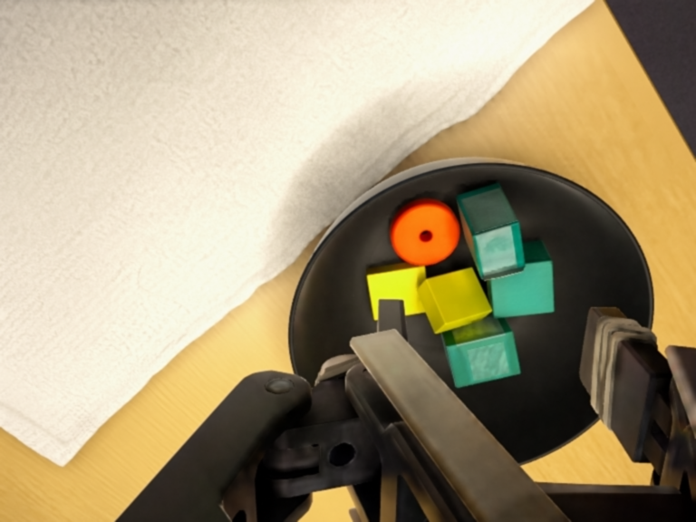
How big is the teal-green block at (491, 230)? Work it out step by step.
True size ≈ 4.6 cm
Opposite edges: (480, 187), (504, 276)
Size in the image = √((504 - 480)² + (276 - 187)²) = 92 px
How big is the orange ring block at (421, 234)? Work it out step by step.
True size ≈ 3.6 cm
Opposite edges: (400, 256), (449, 207)
Size in the image = √((449 - 400)² + (256 - 207)²) = 69 px
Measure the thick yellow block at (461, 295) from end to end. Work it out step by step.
True size ≈ 3.3 cm
Opposite edges: (425, 310), (482, 288)
Size in the image = √((482 - 425)² + (310 - 288)²) = 61 px
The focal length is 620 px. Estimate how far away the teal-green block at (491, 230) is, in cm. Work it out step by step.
Distance from the camera = focal length × true size / size in the image = 620 × 4.6 / 92 = 31.0 cm
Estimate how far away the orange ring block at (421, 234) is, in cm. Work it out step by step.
Distance from the camera = focal length × true size / size in the image = 620 × 3.6 / 69 = 32.3 cm
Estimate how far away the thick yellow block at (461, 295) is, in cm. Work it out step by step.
Distance from the camera = focal length × true size / size in the image = 620 × 3.3 / 61 = 33.5 cm
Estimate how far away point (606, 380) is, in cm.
14.7
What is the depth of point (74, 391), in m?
0.378
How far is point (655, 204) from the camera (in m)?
0.338
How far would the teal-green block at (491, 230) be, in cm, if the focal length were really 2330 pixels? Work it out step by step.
Distance from the camera = focal length × true size / size in the image = 2330 × 4.6 / 92 = 116.5 cm
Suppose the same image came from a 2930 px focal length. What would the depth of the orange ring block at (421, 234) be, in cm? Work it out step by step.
Distance from the camera = focal length × true size / size in the image = 2930 × 3.6 / 69 = 152.9 cm
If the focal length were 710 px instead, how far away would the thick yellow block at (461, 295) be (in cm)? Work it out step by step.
Distance from the camera = focal length × true size / size in the image = 710 × 3.3 / 61 = 38.4 cm
